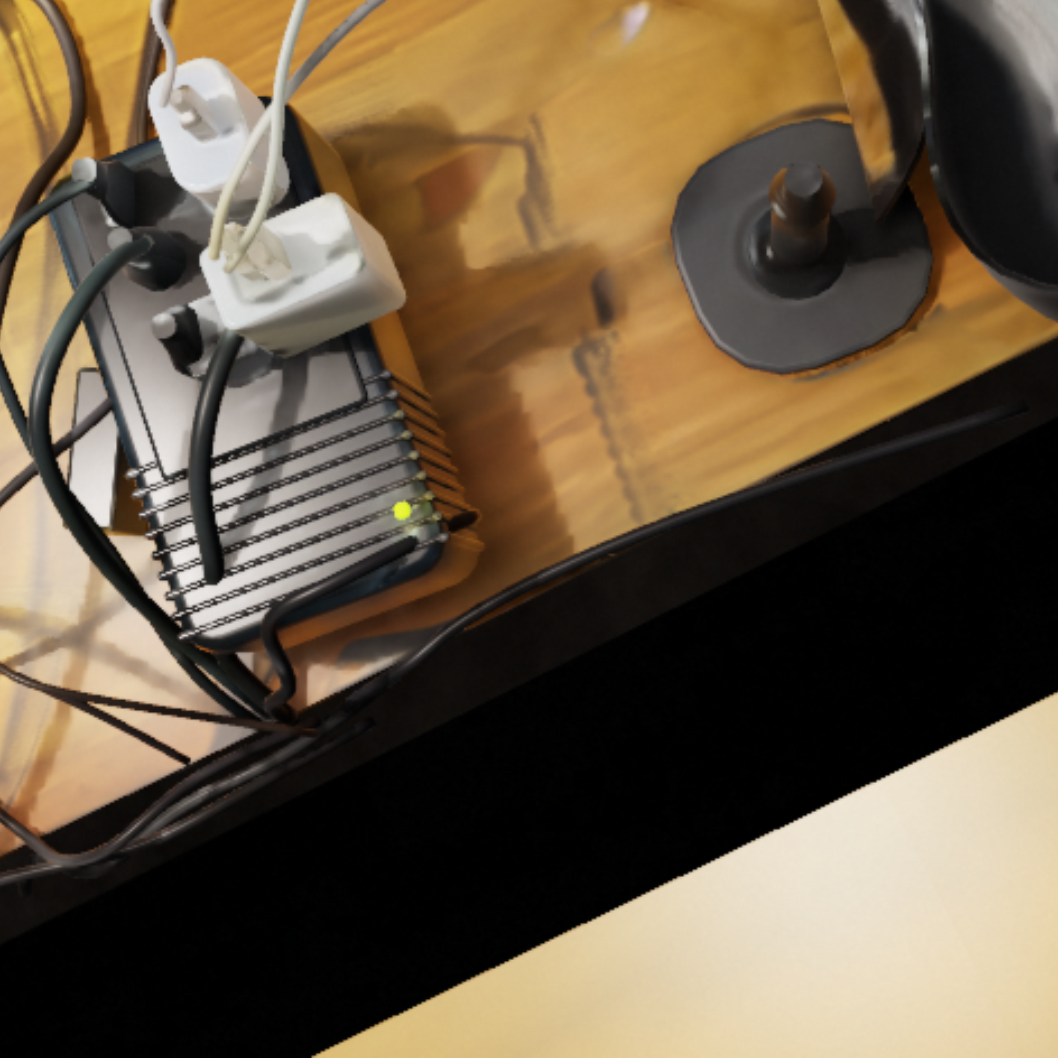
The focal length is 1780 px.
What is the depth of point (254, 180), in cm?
57.2
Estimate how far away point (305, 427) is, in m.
0.589
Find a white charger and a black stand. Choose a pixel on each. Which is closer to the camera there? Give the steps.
White charger: pixel (294, 301), depth ≈ 53.8 cm
Black stand: pixel (765, 272), depth ≈ 63.0 cm
Depths: 53.8 < 63.0
Closer to the camera: white charger
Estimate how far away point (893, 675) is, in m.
0.872
